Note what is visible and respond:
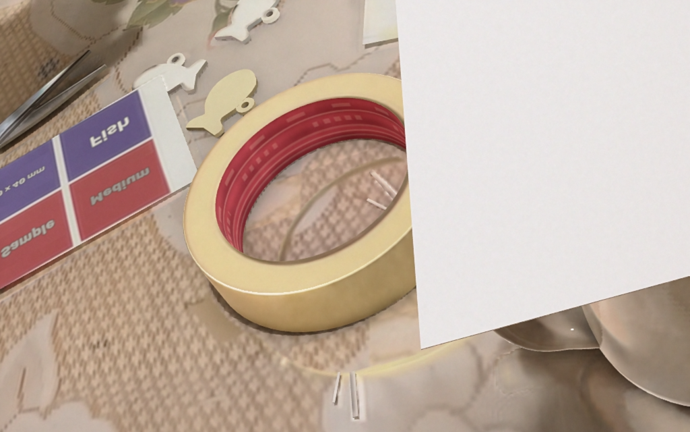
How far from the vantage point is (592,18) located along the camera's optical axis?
0.543 ft

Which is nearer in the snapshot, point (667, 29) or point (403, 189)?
point (667, 29)

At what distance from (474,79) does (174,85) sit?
345 millimetres

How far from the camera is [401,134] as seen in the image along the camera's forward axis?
1.309 feet

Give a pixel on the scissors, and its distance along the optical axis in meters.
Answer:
(11, 126), 0.517 meters

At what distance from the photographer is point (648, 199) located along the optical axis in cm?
14.1

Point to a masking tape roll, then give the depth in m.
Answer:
[249,154], 0.414 m

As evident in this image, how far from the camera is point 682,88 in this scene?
150 mm

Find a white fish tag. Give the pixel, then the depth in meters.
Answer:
(170, 70), 0.502 meters

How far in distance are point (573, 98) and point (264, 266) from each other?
21.9 cm

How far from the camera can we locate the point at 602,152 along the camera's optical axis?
14.9 cm

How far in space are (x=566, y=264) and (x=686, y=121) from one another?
0.029 meters

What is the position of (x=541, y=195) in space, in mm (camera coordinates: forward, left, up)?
(148, -29, 3)

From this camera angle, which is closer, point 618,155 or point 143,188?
point 618,155

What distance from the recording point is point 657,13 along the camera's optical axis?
0.161 m

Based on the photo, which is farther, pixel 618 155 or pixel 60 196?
pixel 60 196

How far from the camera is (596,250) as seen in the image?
0.456ft

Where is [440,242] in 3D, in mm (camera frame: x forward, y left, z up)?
(150, -14, -4)

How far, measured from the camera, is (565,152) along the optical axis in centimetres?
15.1

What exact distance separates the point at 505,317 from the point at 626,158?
0.099 feet

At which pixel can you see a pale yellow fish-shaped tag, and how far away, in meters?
(241, 81), 0.475 meters
